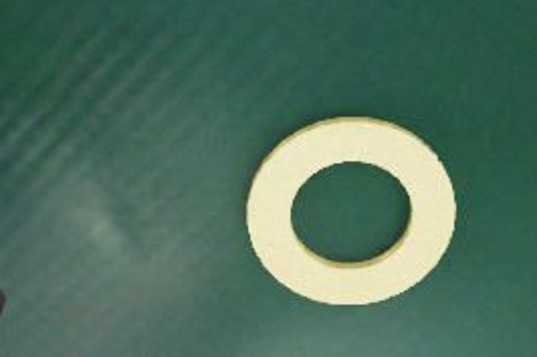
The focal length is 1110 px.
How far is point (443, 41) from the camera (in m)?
0.121
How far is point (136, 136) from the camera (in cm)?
12.5
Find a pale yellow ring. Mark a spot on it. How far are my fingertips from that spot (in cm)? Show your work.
Where the fingertips would meet: pixel (307, 241), depth ≈ 7.4 cm
Pale yellow ring: pixel (332, 148), depth ≈ 12.3 cm
Forward = object depth - fingertip depth = 12.3 - 7.4 = 4.9 cm
Right of the fingertips ≈ 0.5 cm
Down from the fingertips ≈ -0.1 cm
Distance = √(forward² + right² + down²) = √(4.9² + 0.5² + (-0.1)²) = 4.9 cm
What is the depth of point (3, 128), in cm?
12.4
